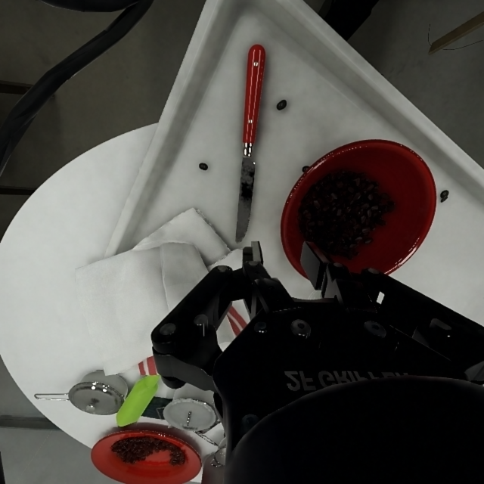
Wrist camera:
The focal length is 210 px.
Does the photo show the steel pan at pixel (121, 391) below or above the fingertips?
below
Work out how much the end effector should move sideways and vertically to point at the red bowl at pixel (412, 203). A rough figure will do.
right 16 cm, up 3 cm
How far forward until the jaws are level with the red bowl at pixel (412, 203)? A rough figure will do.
7 cm
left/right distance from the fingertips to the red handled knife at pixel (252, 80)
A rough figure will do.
left 2 cm
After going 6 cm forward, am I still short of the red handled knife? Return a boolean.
true
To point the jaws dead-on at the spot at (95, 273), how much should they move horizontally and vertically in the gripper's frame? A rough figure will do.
left 22 cm, down 7 cm
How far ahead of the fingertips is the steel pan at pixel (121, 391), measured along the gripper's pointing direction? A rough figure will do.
10 cm
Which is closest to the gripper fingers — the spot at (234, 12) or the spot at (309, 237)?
the spot at (309, 237)
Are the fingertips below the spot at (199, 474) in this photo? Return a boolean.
false
